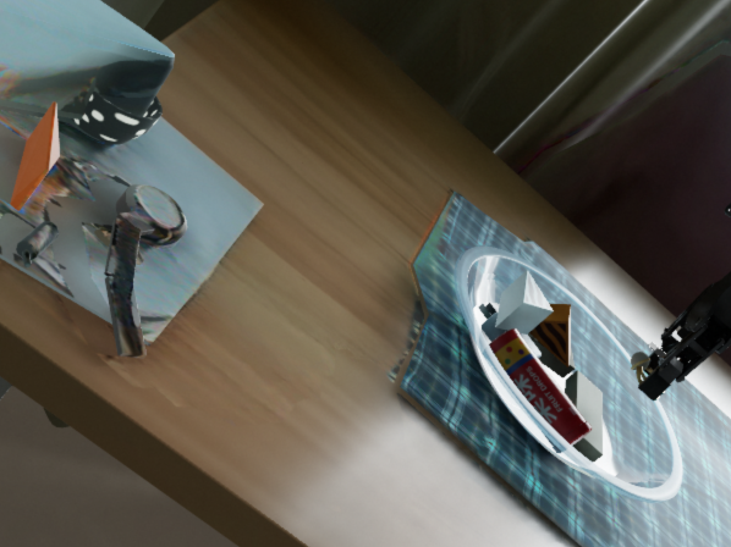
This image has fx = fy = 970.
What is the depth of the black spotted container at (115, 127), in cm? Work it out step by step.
True span ≈ 3.9 cm
Edge pixels: (83, 116), (155, 122)
Apparent span = sqrt((155 - 83)^2 + (122 - 116)^2) = 72 px
Distance = focal length * true span / apparent span = 970 * 3.9 / 72 = 52.5 cm
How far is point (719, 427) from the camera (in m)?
0.951
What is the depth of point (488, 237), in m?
0.866
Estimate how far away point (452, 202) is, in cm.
86.3
